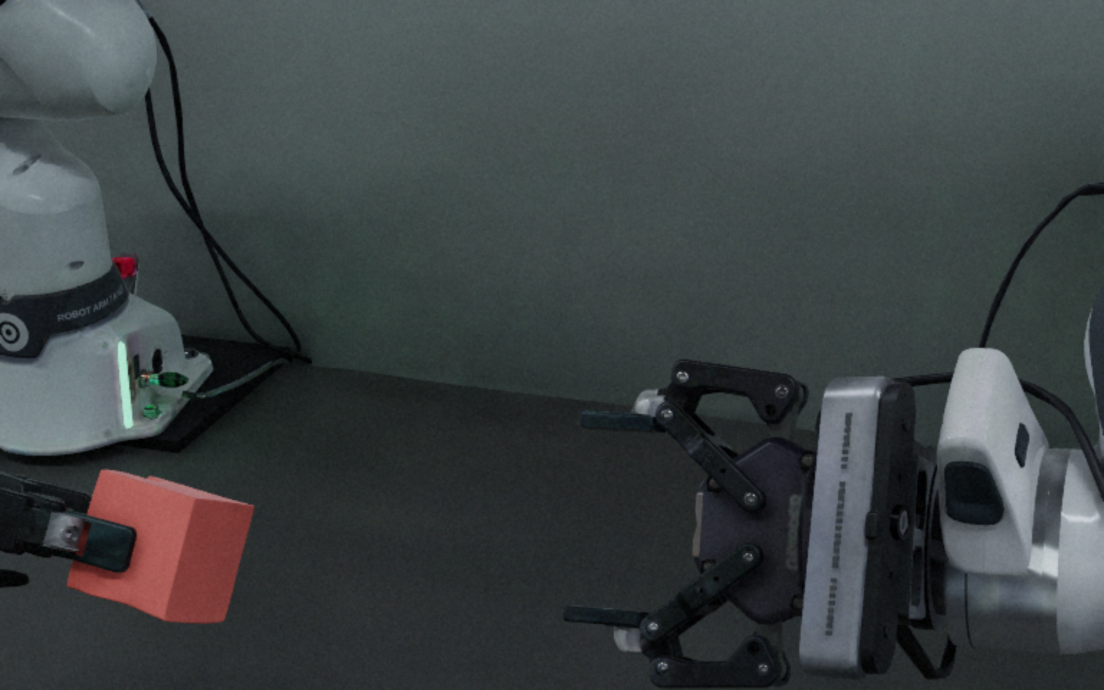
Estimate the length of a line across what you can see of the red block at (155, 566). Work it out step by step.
Real size ≈ 6.8 cm
Edge pixels: (142, 612), (179, 484)
Size in the image = √((179 - 142)² + (612 - 484)²) = 133 px
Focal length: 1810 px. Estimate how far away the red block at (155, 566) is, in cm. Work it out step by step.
Distance from the camera = focal length · real size / size in the image = 1810 · 6.8 / 133 = 92.5 cm
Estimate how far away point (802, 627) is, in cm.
72.1
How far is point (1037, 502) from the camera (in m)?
0.743
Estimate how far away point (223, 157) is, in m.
1.679
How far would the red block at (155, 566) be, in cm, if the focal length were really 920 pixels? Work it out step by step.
Distance from the camera = focal length · real size / size in the image = 920 · 6.8 / 133 = 47.0 cm
